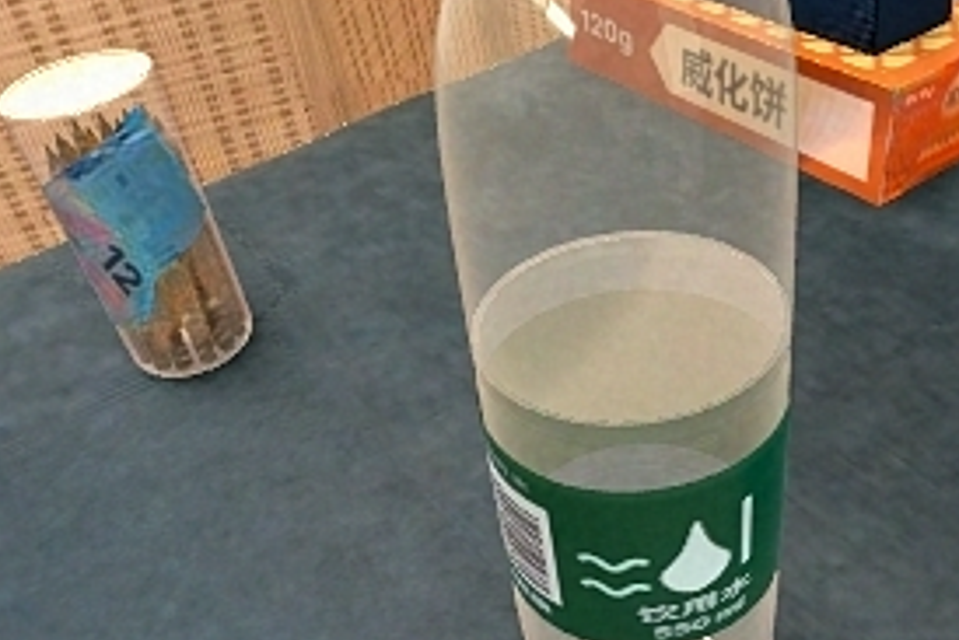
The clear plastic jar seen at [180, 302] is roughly 2.1 inches across.
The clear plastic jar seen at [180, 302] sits 15.7 inches from the camera.
